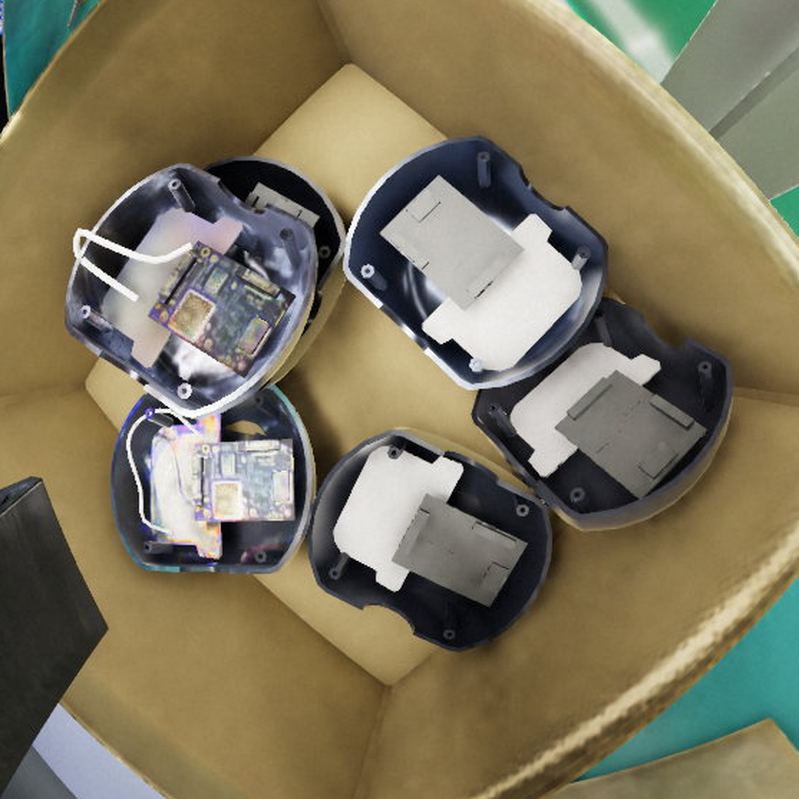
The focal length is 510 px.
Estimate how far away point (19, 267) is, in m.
0.155
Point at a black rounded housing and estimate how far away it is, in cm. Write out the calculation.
Pixel: (398, 530)
Endpoints: (322, 483), (539, 591)
Size in the image = sqrt((539 - 322)**2 + (591 - 483)**2) = 242 px
Physical size ~ 11.2 cm
Distance from the camera = focal length * physical size / size in the image = 510 * 11.2 / 242 = 23.6 cm
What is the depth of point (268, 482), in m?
0.227
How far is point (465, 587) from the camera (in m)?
0.237
